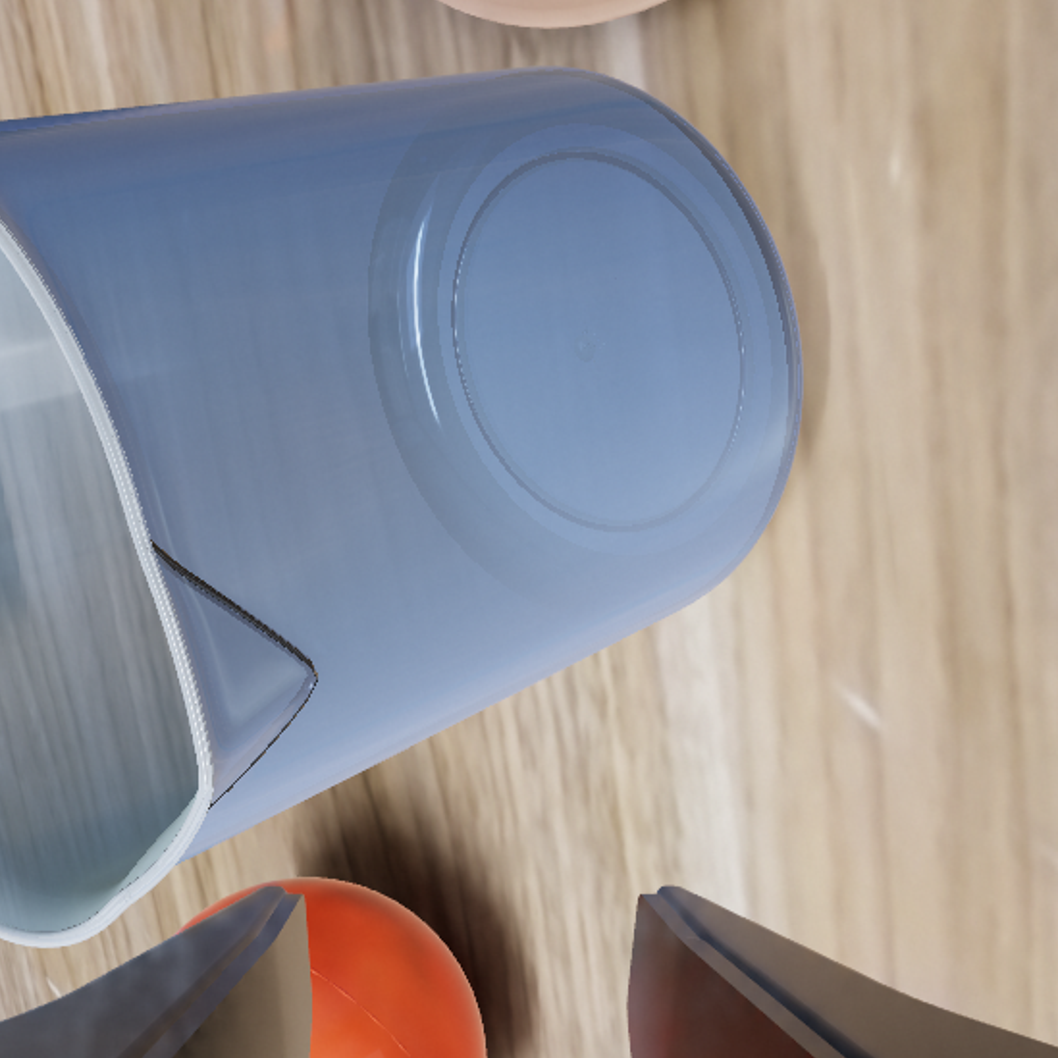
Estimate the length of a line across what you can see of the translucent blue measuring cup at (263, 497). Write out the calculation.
Real size ≈ 6.6 cm
Opposite edges: (238, 96), (283, 810)
Size in pixels = √((283 - 238)² + (810 - 96)²) = 715 px
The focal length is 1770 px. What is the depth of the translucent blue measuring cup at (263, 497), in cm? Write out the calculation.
Distance from the camera = focal length × real size / size in pixels = 1770 × 6.6 / 715 = 16.3 cm
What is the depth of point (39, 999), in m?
0.390
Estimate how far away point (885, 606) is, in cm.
20.2
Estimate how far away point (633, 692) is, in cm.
23.4
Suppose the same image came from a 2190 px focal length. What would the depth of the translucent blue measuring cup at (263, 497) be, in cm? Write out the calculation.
Distance from the camera = focal length × real size / size in pixels = 2190 × 6.6 / 715 = 20.2 cm
